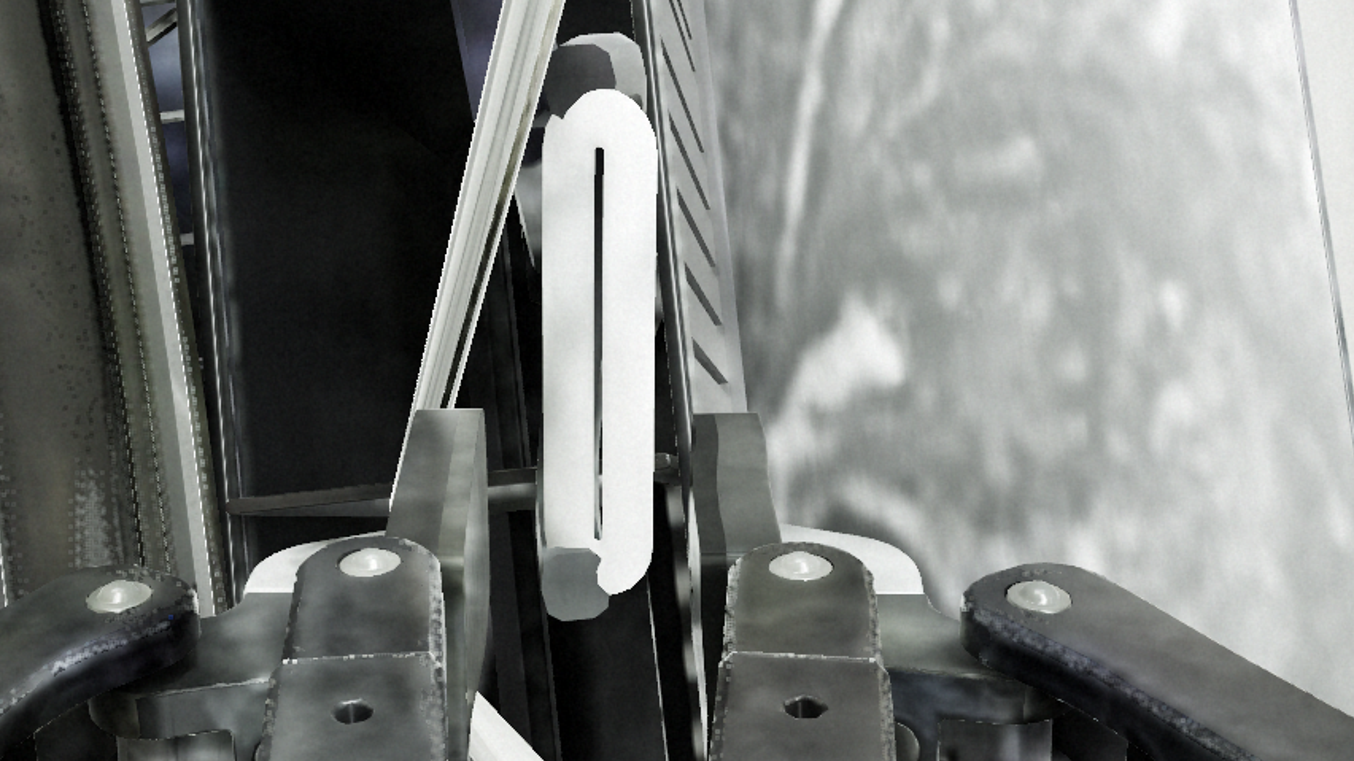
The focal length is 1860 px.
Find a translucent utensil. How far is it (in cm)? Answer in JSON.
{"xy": [479, 223], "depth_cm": 19.3}
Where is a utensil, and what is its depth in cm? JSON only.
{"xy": [587, 196], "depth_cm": 18.9}
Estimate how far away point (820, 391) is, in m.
0.383
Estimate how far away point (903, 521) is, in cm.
37.8
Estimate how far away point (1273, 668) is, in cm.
36.6
